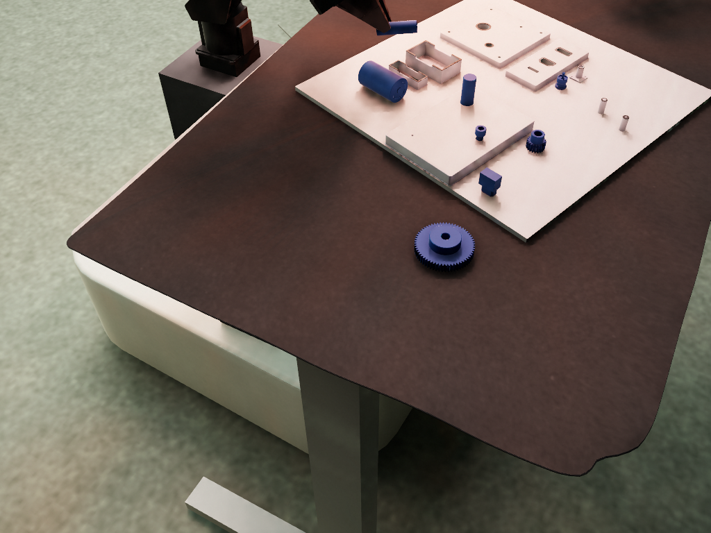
The difference in camera distance, the large blue cylinder at [387, 82] minus the large blue gear at [444, 255], is 16 cm.
Looking through the camera, the thin blue rod at [398, 26] is about 88 cm away.
The camera's distance to pixel [340, 293] comes out to 71 cm.
